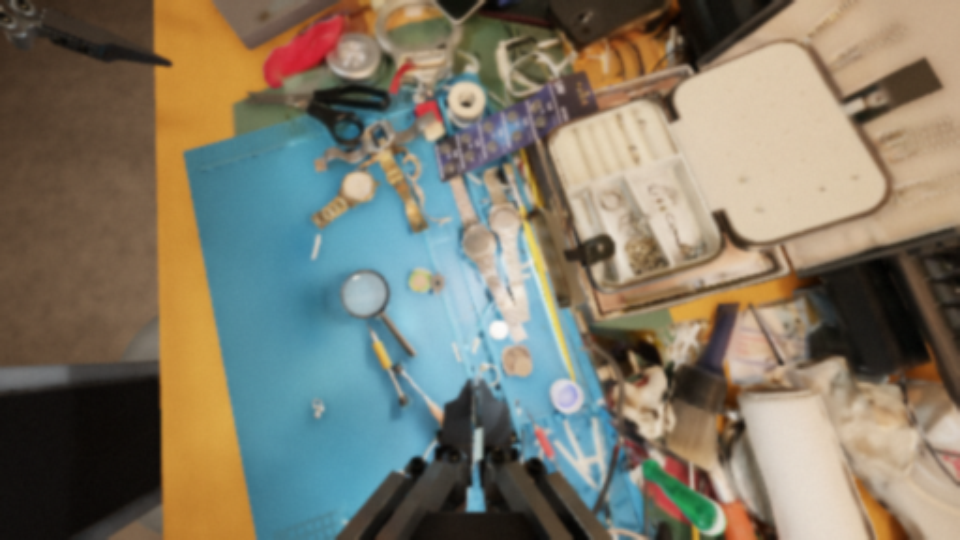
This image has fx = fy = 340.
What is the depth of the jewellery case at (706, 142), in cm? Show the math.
Physical span ≈ 15.6 cm
Edges: (682, 79), (748, 251)
Span in pixels = √((748 - 682)² + (251 - 79)²) = 184 px
Distance = focal length × physical span / span in pixels = 340 × 15.6 / 184 = 28.8 cm
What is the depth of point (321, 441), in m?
0.329
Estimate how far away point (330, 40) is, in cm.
38.4
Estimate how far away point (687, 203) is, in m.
0.294
